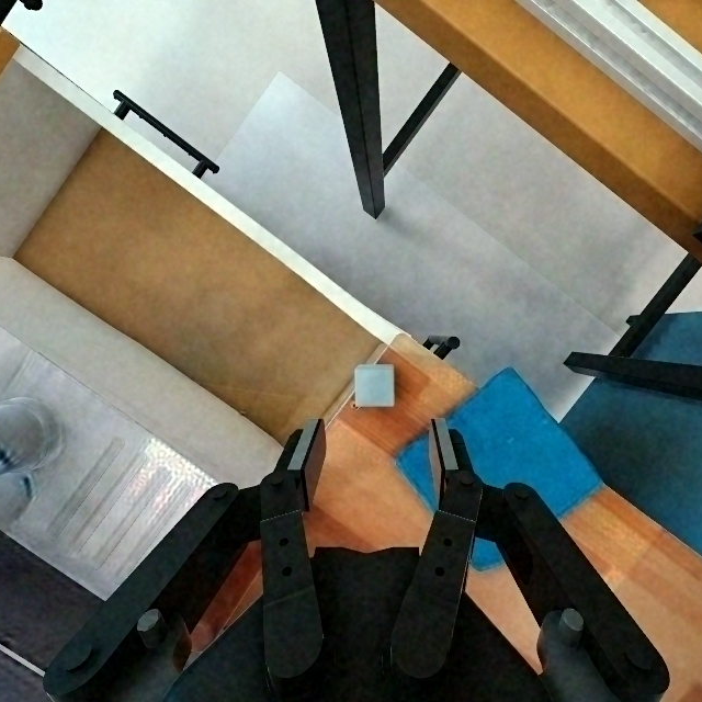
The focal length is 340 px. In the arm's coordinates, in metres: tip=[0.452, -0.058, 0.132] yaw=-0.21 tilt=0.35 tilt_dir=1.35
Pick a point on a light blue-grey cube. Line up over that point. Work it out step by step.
Light blue-grey cube: pixel (370, 389)
Where the gripper would land: (381, 407)
Offset right in the image ≈ -0.005 m
Offset up in the image ≈ 0.016 m
Image right, in the arm's axes = (cos(yaw), sin(yaw)) = (cos(-0.21), sin(-0.21)) = (0.978, -0.208)
Image up, in the arm's axes = (-sin(yaw), cos(yaw)) = (0.208, 0.978)
Move = offset right × image right + offset up × image up = -0.005 × (0.978, -0.208) + 0.016 × (0.208, 0.978) = (-0.002, 0.017) m
New position = tip + move = (0.452, -0.058) + (-0.002, 0.017) = (0.450, -0.041) m
Distance to move = √((-0.002)² + 0.017²) = 0.017 m
Lined up before the move (within 0.02 m)? 0.017 < 0.02, so yes
